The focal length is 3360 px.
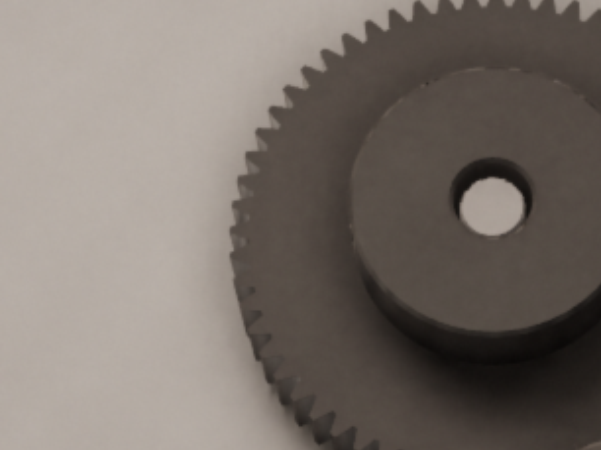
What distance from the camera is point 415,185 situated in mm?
388

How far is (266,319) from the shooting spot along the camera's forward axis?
1.295 ft

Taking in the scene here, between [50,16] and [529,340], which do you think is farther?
[50,16]

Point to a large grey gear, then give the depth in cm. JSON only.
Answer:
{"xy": [529, 337], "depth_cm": 38.3}

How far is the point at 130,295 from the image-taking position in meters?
0.41

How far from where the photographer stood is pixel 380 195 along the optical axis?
15.28 inches

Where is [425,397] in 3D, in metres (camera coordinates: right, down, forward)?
(0.014, 0.020, 0.390)

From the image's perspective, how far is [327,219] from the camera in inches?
15.70

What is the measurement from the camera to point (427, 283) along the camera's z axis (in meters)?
0.38

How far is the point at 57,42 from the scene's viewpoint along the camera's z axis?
0.42 meters

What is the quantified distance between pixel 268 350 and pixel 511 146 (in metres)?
0.04

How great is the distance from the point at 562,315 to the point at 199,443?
0.159 ft

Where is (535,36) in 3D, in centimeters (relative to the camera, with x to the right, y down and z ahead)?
(2.8, -2.3, 40.5)

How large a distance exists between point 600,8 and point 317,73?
0.115ft

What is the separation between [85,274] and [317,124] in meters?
0.03

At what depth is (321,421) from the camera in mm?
392
